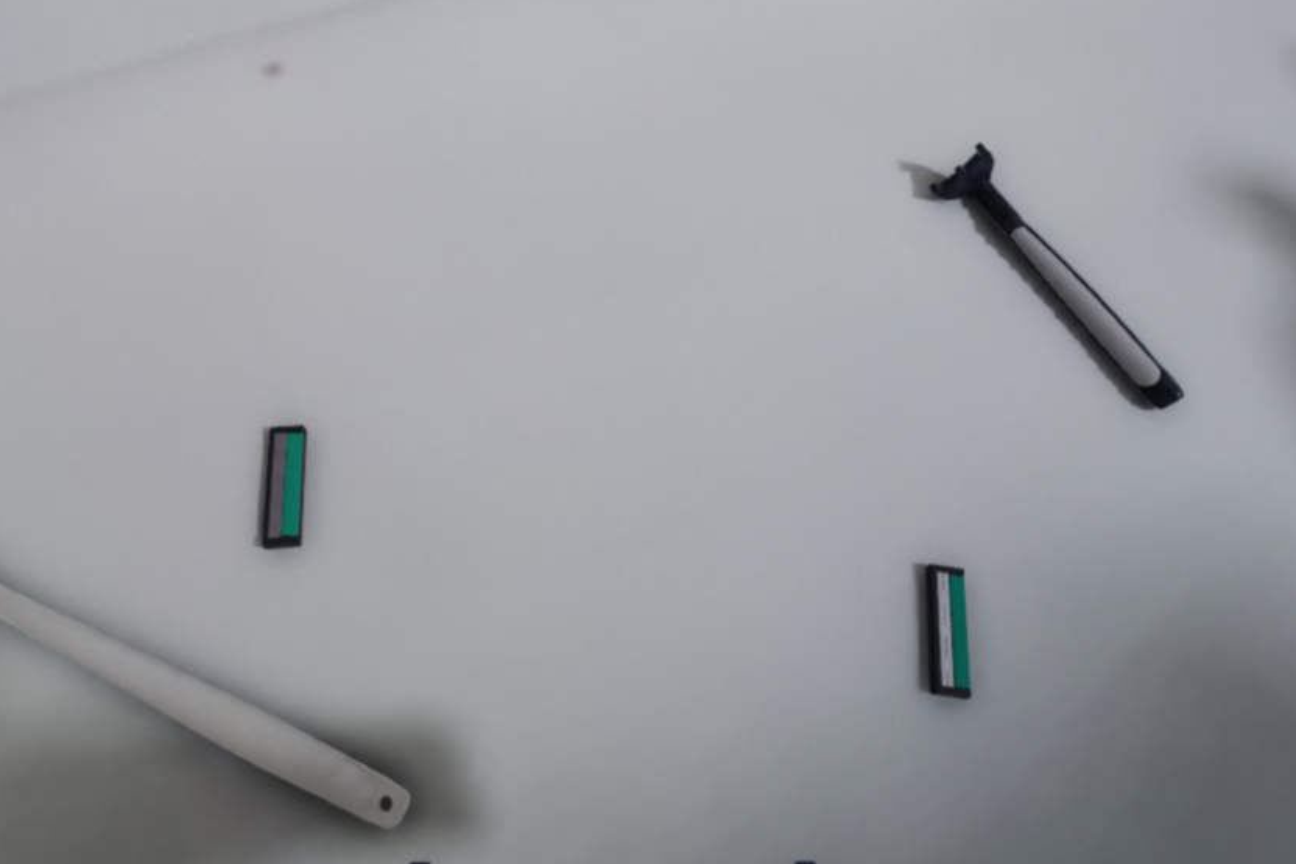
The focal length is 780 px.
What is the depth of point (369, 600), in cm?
23.0
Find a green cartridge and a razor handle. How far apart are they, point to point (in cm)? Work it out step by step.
Green cartridge: at (946, 659), depth: about 23.0 cm
Razor handle: at (1122, 343), depth: about 27.3 cm
Difference in the image plane: about 12.6 cm
Depth difference = 27.3 - 23.0 = 4.3 cm
Straight-line distance = sqrt(difference in the image plane^2 + depth difference^2) = sqrt(12.6^2 + 4.3^2) = 13.3 cm
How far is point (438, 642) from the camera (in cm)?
22.7
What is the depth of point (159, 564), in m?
0.230
